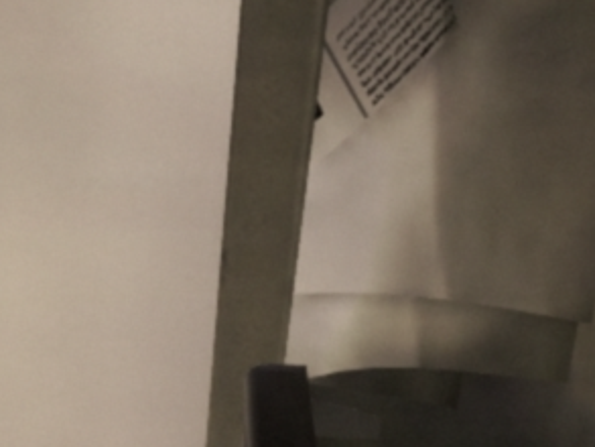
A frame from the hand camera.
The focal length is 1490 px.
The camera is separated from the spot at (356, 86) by 49.2 centimetres.
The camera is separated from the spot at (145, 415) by 39.4 centimetres.
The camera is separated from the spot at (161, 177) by 34.1 centimetres.
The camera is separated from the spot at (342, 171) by 53.9 centimetres.
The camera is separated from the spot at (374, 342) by 57.8 centimetres.
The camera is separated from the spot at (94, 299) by 36.6 centimetres.
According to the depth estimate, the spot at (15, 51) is 31.7 centimetres from the camera.
